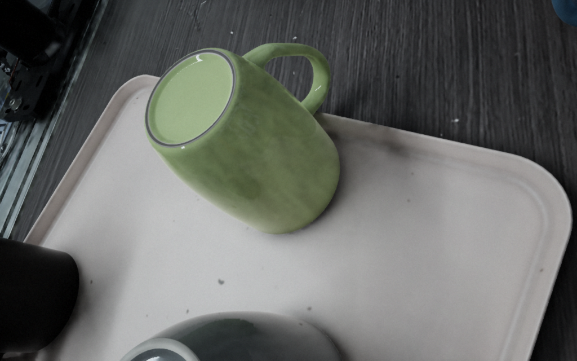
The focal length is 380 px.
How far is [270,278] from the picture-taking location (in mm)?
243

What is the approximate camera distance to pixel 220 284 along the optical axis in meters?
0.256

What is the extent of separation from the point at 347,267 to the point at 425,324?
0.051 meters

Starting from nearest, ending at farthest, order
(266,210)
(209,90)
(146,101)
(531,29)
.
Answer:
(209,90), (266,210), (531,29), (146,101)

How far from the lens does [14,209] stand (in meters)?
0.400

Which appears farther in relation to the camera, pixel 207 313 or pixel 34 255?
pixel 34 255

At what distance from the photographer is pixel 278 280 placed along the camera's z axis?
0.787ft

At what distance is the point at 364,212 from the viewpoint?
0.764 ft

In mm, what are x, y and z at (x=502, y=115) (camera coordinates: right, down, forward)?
(127, -39, 225)

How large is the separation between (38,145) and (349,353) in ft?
1.354

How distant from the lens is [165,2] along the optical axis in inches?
17.00

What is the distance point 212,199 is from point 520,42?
21.3cm

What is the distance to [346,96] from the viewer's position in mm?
278

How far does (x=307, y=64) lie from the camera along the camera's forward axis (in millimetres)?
307

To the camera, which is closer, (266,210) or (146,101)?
(266,210)

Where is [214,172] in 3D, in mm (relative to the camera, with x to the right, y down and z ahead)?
(-35, -4, 178)

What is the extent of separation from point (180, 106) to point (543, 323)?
7.97 inches
